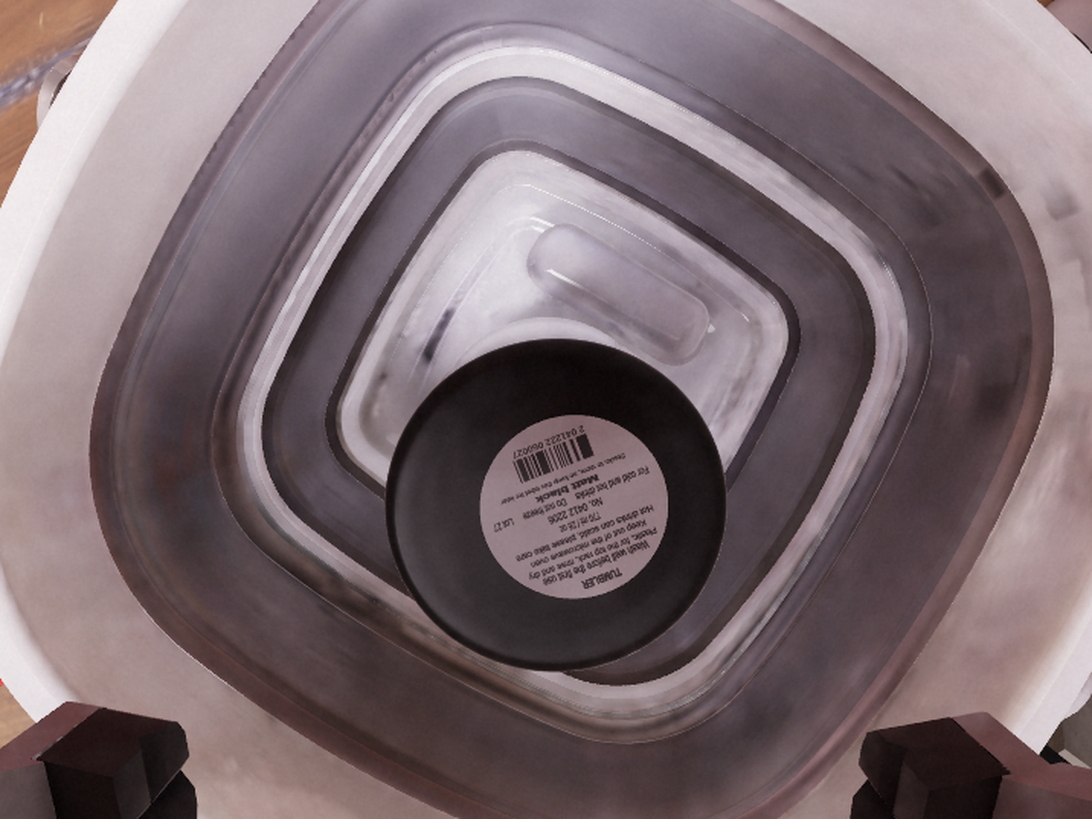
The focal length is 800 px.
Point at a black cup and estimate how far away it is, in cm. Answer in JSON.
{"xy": [505, 520], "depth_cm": 15.7}
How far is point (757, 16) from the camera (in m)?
0.174
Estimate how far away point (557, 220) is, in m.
0.323
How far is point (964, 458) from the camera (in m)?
0.183
